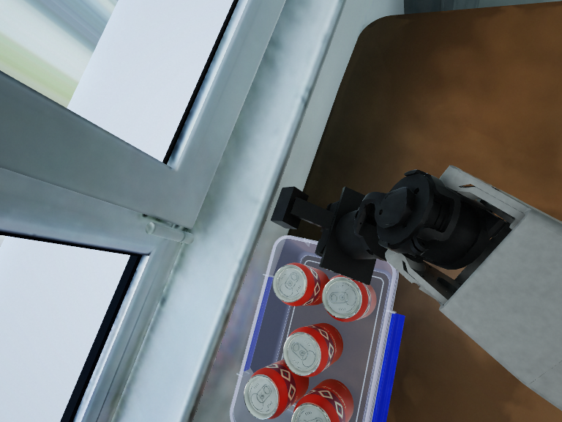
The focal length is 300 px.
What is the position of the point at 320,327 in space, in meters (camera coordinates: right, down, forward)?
(0.060, 0.178, 0.455)

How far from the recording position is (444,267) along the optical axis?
0.238 m

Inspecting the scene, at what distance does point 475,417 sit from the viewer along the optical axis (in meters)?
0.407

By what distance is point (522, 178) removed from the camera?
459 millimetres

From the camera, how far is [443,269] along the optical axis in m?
0.470

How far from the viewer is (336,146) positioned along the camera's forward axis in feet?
1.984

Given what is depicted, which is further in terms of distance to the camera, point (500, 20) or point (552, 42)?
point (500, 20)

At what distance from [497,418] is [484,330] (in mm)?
327

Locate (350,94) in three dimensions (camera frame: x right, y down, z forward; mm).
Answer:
(147, -246, 624)

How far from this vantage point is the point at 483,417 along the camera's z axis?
0.404 metres

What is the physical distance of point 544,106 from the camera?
47.2 centimetres

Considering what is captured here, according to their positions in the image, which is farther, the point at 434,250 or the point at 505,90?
the point at 505,90

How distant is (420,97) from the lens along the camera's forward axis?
0.560 meters

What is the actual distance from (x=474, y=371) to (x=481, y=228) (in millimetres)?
323

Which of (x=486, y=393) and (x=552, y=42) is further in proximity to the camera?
(x=552, y=42)

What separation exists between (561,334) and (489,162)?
39.3cm

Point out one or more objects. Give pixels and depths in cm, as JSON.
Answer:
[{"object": "red can", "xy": [302, 289], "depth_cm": 43.3}]

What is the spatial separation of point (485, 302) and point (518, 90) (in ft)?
1.564
